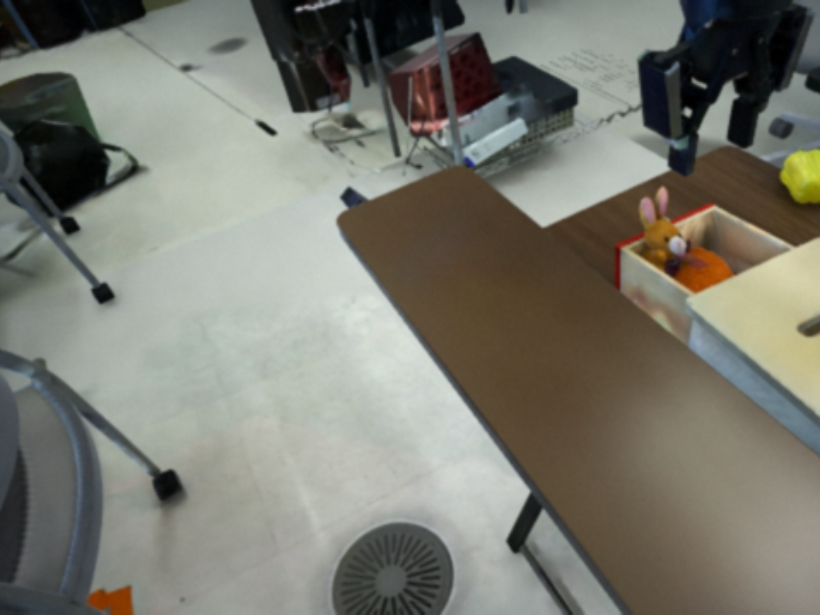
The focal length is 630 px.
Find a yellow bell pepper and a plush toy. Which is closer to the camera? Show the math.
Yellow bell pepper: at (795, 175), depth: about 73.1 cm
Plush toy: at (679, 251), depth: about 55.8 cm
Comparison: 55.8 < 73.1
Closer: plush toy
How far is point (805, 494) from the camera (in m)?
0.349
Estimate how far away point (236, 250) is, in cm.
204.6
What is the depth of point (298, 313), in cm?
178.1
